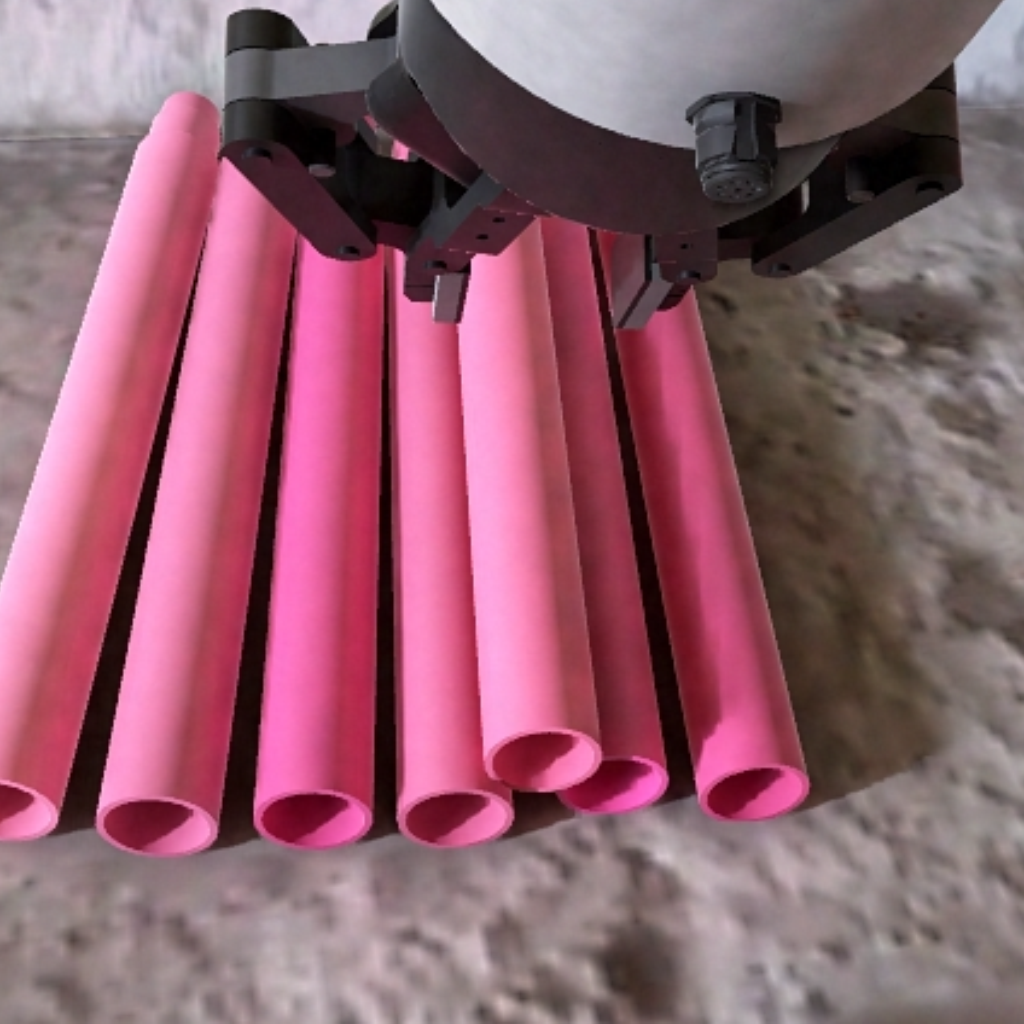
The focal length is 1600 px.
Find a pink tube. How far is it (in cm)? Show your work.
Location: (329, 660)
Endpoints: (275, 540), (378, 548)
Apparent size = √((378 - 275)² + (548 - 540)²) = 103 px
True size ≈ 2.4 cm
Distance from the camera = focal length · true size / apparent size = 1600 · 2.4 / 103 = 37.3 cm
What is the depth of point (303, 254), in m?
0.45
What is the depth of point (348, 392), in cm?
40.7
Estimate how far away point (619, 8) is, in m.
0.17
